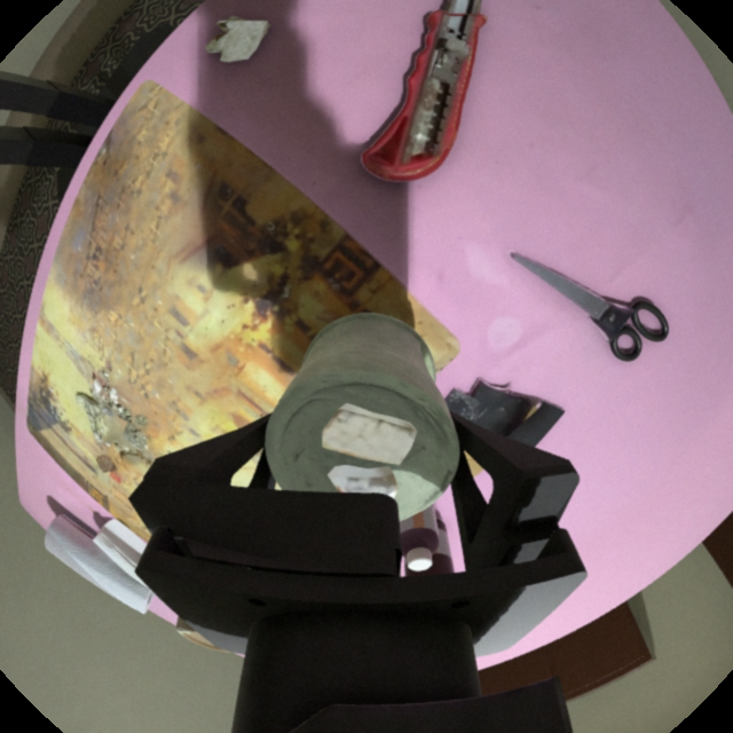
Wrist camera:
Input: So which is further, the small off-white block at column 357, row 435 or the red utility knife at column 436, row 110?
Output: the red utility knife
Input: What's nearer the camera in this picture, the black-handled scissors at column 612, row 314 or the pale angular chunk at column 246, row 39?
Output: the pale angular chunk
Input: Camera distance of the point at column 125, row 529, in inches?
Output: 13.4 inches
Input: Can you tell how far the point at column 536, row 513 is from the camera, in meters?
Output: 0.081 meters
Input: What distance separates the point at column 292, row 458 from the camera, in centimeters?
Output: 13.3 centimeters
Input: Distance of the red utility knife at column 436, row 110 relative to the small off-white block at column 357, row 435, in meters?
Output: 0.187 meters
